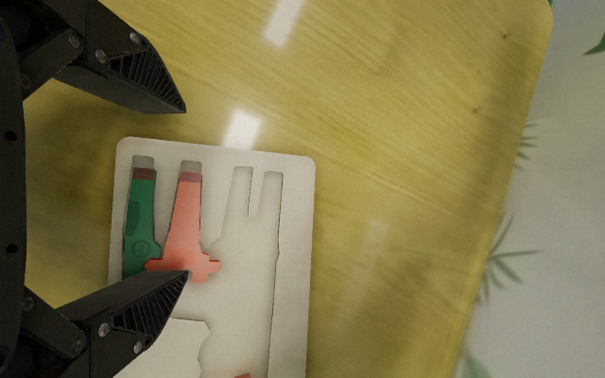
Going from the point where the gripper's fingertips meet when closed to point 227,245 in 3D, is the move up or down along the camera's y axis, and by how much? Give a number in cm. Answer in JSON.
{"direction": "down", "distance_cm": 3.2}

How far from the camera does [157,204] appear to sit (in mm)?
198

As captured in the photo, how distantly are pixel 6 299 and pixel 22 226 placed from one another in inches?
0.60

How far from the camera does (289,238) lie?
0.748 feet

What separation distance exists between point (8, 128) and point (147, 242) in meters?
0.139

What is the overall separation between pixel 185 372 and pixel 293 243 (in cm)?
11.0

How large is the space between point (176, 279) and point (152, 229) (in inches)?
2.04

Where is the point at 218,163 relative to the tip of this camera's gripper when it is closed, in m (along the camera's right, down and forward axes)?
(0.018, -0.025, 0.020)

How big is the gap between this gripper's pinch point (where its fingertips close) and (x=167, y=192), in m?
0.016

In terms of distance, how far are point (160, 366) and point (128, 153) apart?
0.137 meters

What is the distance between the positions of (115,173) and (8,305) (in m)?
0.140

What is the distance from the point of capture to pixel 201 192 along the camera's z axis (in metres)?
0.208

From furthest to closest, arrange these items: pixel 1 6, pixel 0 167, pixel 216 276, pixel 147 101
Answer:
pixel 216 276, pixel 147 101, pixel 1 6, pixel 0 167

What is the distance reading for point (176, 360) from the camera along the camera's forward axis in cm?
20.1

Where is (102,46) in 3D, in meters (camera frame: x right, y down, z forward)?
(-0.072, -0.052, 0.112)

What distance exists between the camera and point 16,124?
6.8cm

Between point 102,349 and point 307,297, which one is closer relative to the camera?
point 102,349

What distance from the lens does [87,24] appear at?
0.344ft

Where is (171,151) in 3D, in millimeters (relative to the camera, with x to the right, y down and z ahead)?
(-86, -24, 202)

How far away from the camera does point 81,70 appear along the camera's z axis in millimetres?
109

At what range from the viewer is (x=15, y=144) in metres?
0.067

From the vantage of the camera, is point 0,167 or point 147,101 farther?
point 147,101

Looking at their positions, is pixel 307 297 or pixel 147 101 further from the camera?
pixel 307 297

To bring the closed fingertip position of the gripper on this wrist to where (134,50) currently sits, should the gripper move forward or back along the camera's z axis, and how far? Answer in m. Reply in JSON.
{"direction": "back", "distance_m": 0.061}

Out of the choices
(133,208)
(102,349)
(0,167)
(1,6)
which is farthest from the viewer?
(133,208)

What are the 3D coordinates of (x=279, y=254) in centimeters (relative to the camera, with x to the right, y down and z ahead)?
(-1.7, 4.8, 22.5)

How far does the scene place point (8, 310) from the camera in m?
0.066
